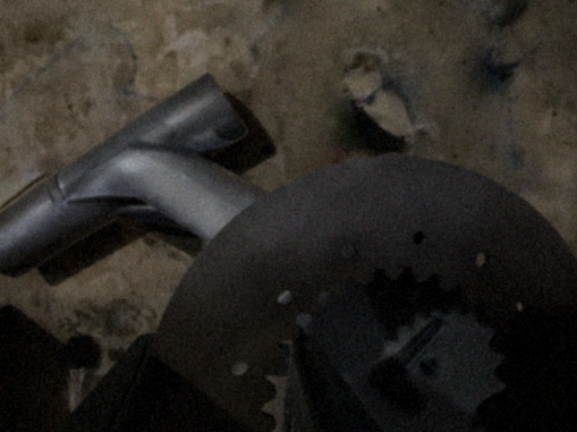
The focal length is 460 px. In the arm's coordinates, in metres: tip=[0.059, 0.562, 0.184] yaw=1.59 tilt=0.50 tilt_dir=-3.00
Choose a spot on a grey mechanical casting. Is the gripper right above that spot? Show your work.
Grey mechanical casting: pixel (184, 184)
Where the gripper would land: (250, 252)
Offset right in the picture ≈ -0.045 m
Offset up in the picture ≈ 0.044 m
Picture right, in the arm's axes = (cos(yaw), sin(yaw)) = (cos(1.59), sin(1.59)) = (-0.019, 1.000)
Picture up, in the arm's axes = (-sin(yaw), cos(yaw)) = (-1.000, -0.019)
Move = offset right · picture right + offset up · picture up = -0.045 · (-0.019, 1.000) + 0.044 · (-1.000, -0.019) = (-0.043, -0.046) m
Target = tip + move = (0.059, 0.562) + (-0.043, -0.046) = (0.016, 0.516) m
Length of the move = √((-0.043)² + (-0.046)²) = 0.063 m
Lined up (within 0.02 m)? 0.063 ≥ 0.02, so no
